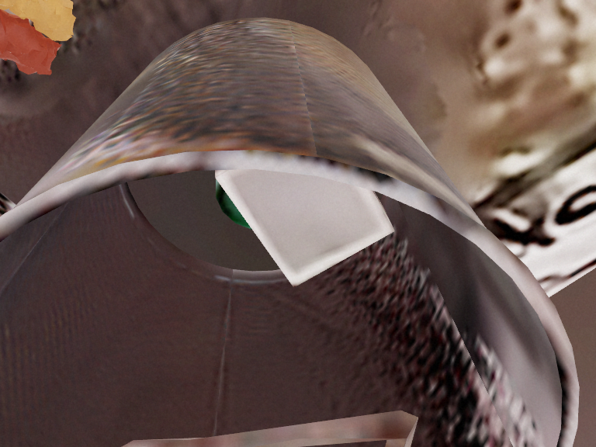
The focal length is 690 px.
Figure out the depth difference between the surface at (417, 327) and the closer surface at (19, 304)
I need it in inches. -> 1.2
Which is the closer of the two, the surface at (470, 439) or the surface at (303, 272)? -> surface at (470, 439)
am i right that the surface at (105, 205) is further from camera than the surface at (512, 406)
(yes/no) -> yes
Guess how far the surface at (343, 350) is from the lens. I need it in inches. -> 7.5
dist the surface at (19, 304) to the surface at (512, 406)? I need it in inches. -> 3.9
